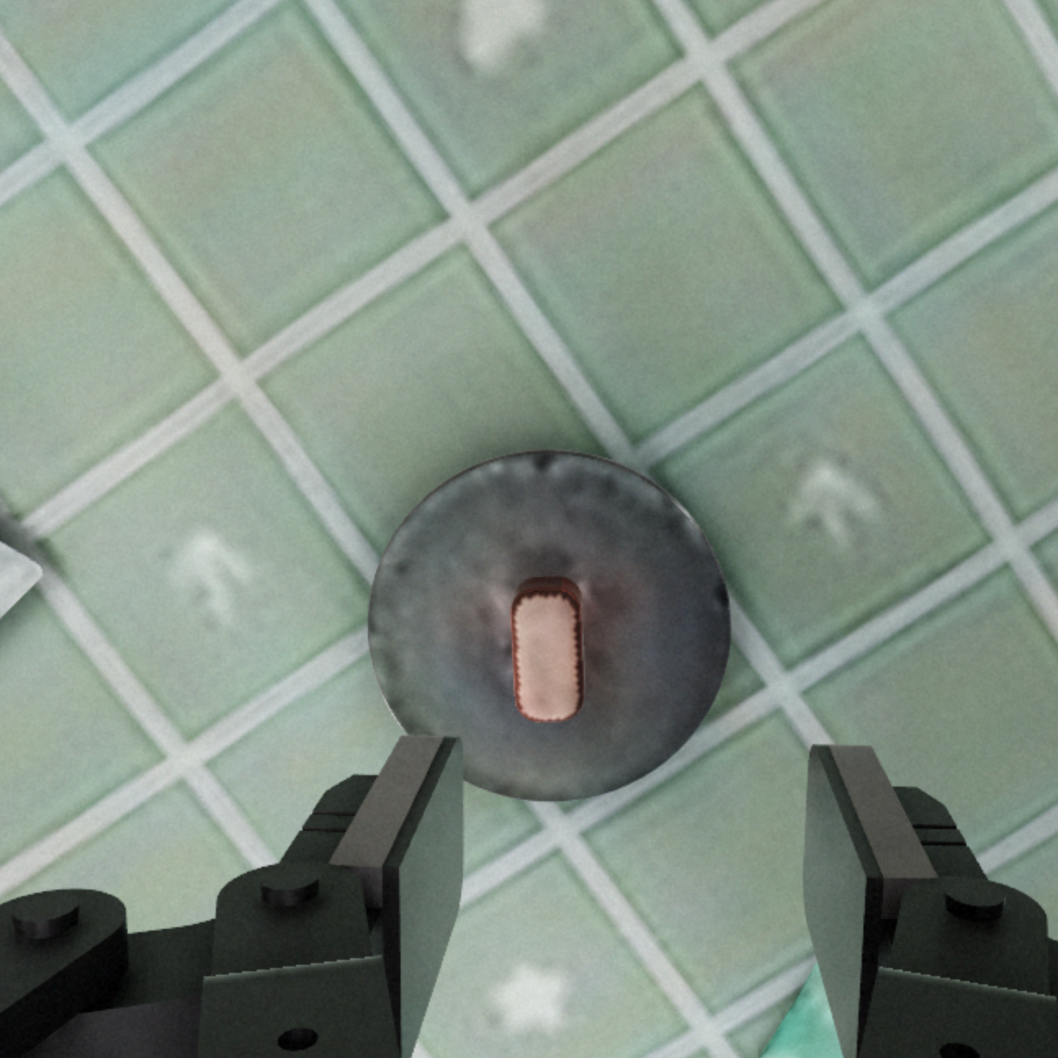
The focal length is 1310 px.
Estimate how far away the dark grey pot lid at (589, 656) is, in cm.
21.9
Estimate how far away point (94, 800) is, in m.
0.24
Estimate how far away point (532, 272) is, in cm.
22.4
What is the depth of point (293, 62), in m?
0.22
